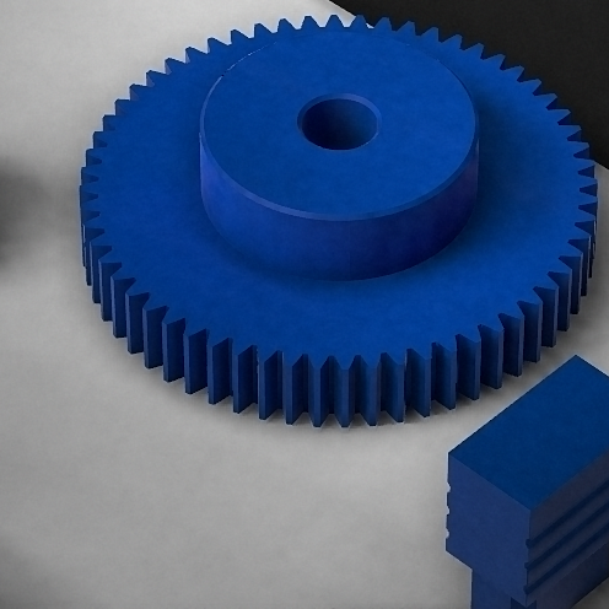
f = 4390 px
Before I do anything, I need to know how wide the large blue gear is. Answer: 0.062 meters
